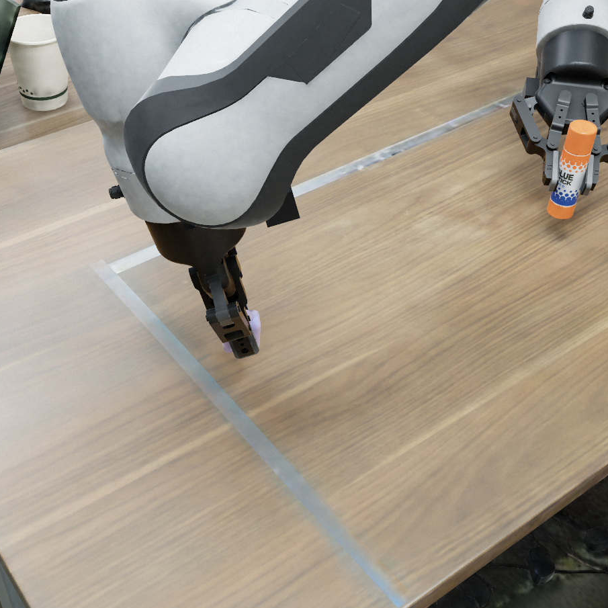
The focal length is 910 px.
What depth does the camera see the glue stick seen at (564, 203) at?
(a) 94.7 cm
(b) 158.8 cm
(a) 94.7 cm
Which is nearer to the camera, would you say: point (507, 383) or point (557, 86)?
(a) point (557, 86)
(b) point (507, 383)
(b) point (507, 383)
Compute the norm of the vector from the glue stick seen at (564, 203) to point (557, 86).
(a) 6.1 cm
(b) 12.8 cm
(b) 12.8 cm
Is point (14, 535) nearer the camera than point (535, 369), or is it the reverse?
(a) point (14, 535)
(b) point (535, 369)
(a) point (14, 535)
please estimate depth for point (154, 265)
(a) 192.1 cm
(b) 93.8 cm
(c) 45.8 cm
(b) 93.8 cm
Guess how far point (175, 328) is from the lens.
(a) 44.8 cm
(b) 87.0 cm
(b) 87.0 cm
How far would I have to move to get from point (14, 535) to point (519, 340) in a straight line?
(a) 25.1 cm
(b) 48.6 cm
(b) 48.6 cm
